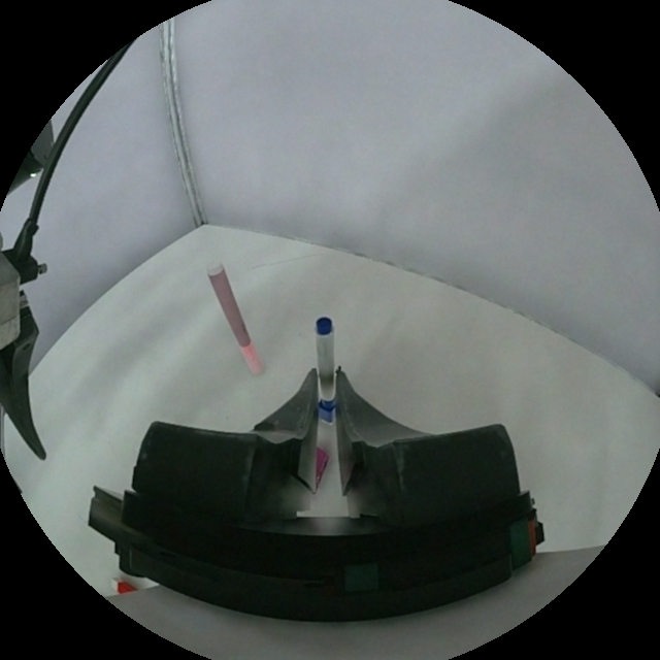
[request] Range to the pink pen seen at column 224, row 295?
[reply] 15.2 centimeters
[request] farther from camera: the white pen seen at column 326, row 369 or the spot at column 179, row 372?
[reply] The spot at column 179, row 372
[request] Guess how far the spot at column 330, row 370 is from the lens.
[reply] 13.1 centimeters
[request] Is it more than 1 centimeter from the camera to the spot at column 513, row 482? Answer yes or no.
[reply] Yes
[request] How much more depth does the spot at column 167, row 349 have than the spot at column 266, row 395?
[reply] 3.9 centimeters
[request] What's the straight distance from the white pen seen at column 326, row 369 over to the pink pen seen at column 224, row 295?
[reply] 8.6 centimeters
